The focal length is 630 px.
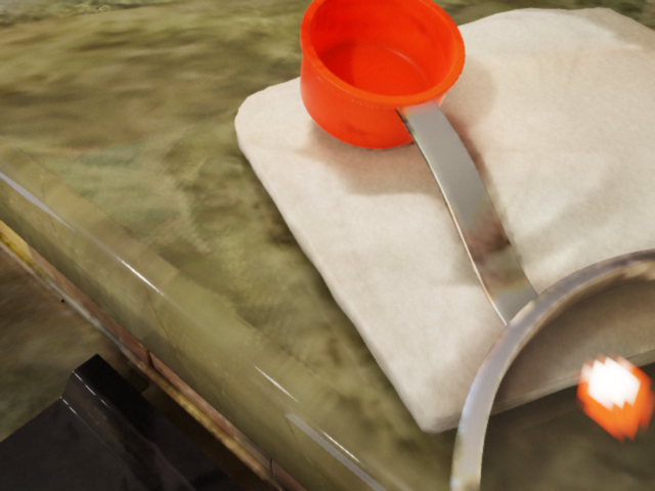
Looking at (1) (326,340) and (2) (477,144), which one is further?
(2) (477,144)

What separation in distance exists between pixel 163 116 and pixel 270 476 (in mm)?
194

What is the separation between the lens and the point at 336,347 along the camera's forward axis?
0.189 meters

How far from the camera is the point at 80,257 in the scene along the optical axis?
22.6cm

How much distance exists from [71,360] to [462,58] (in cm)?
30.0

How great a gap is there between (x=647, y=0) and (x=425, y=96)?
24.6cm

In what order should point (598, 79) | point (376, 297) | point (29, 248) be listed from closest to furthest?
point (376, 297) < point (598, 79) < point (29, 248)

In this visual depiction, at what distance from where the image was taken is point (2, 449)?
13.33 inches

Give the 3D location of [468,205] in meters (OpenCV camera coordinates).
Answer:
(0.043, -0.012, 0.194)

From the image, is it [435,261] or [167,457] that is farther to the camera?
[167,457]

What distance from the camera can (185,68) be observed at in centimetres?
30.4

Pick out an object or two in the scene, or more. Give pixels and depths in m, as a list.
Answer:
- red cup [380, 104]: 0.210 m

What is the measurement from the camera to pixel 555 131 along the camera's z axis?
24.9 cm

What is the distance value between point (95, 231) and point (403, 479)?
0.135 meters

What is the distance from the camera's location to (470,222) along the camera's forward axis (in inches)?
7.56

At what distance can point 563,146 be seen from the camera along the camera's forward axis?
242mm

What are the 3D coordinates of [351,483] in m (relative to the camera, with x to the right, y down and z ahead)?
(0.006, 0.064, 0.168)

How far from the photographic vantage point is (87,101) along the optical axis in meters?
0.280
